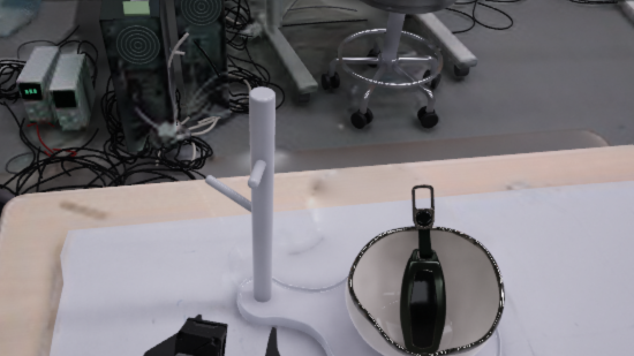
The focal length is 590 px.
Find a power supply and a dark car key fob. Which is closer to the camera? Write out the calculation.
Power supply: pixel (66, 89), depth ≈ 186.3 cm
Dark car key fob: pixel (425, 297), depth ≈ 53.8 cm
Comparison: 53.8 < 186.3
Answer: dark car key fob
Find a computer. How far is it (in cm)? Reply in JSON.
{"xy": [155, 104], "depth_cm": 179.1}
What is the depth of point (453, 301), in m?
0.58
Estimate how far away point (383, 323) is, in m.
0.57
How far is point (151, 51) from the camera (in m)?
1.66
